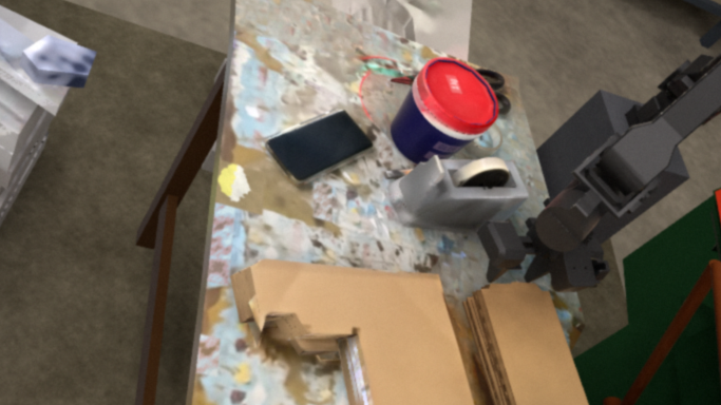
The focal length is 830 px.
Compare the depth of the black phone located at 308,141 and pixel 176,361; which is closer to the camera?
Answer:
black phone located at 308,141
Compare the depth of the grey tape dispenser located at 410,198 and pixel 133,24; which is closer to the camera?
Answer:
grey tape dispenser located at 410,198
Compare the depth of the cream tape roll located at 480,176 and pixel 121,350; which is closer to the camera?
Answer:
cream tape roll located at 480,176
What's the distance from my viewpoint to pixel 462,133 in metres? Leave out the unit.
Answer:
1.19
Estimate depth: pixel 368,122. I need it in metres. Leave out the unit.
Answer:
1.26
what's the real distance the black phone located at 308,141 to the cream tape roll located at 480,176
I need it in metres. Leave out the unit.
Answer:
0.25
